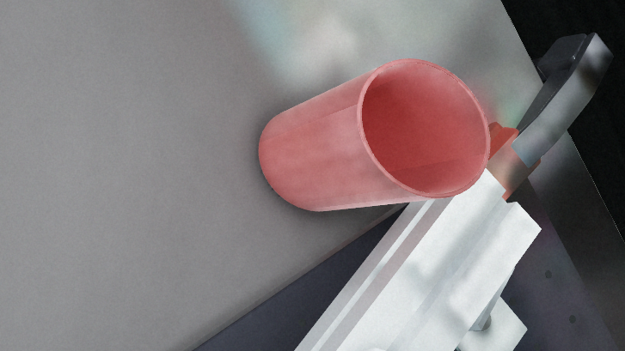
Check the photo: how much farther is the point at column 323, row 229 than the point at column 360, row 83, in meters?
0.095

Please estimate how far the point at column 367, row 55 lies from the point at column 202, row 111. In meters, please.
0.090

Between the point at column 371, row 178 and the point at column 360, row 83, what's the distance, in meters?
0.037

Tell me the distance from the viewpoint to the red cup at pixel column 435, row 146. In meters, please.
0.600

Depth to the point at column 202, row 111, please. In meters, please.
0.626

